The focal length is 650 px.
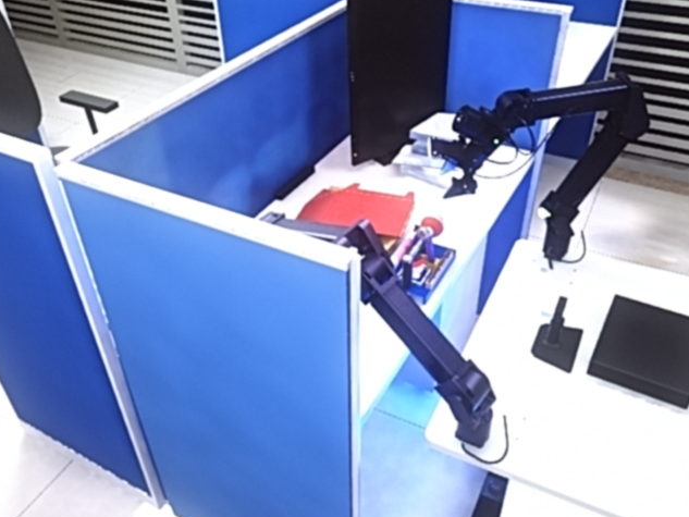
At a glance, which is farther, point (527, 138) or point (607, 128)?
point (527, 138)

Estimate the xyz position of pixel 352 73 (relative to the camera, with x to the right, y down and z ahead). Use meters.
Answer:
(0.020, -0.505, 1.766)

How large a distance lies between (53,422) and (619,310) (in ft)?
5.273

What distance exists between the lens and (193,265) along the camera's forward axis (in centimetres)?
111.1

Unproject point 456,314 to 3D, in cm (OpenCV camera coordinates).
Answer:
(37.1, 18.4, 216.9)

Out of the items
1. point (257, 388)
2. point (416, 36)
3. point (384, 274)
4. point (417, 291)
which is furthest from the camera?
point (416, 36)

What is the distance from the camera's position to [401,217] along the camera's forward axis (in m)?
1.654

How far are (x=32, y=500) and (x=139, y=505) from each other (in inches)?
13.17

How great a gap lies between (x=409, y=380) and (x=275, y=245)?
137.2 centimetres

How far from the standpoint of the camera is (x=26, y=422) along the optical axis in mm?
2073

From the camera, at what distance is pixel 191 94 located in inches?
55.22

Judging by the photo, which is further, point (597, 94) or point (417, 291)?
point (417, 291)

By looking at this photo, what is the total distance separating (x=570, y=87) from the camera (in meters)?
1.363

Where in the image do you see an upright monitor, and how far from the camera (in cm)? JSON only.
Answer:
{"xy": [417, 48], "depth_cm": 186.4}

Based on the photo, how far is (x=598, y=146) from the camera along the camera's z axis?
1428mm

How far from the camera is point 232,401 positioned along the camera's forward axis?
1.318 metres

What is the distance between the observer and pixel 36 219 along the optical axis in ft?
4.241

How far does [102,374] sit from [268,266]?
2.510ft
